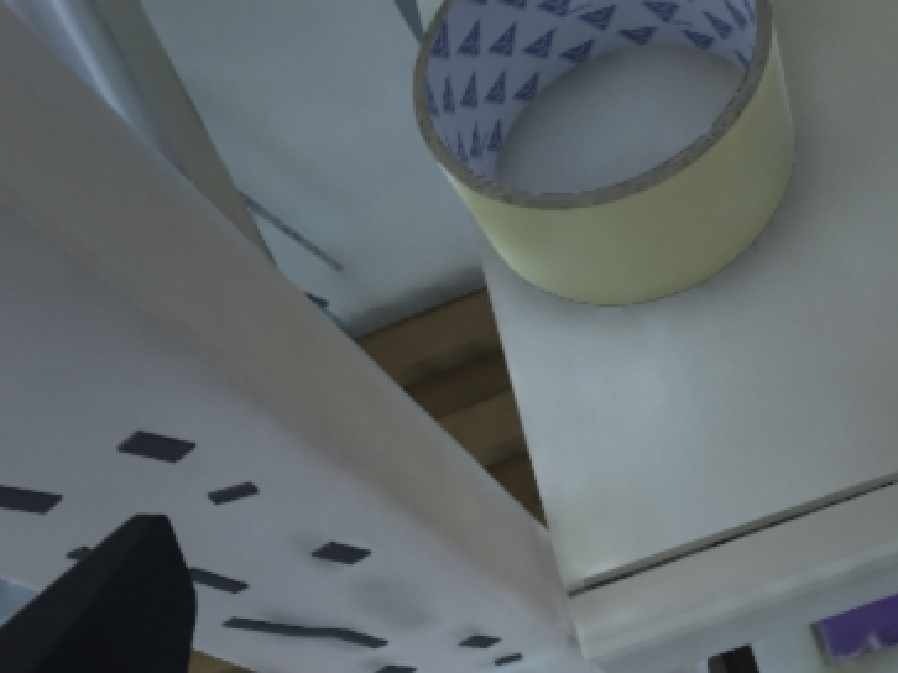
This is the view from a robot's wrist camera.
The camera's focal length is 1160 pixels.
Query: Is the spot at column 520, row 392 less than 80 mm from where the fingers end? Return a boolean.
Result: false
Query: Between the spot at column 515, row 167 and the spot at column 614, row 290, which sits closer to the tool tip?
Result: spot at column 614, row 290
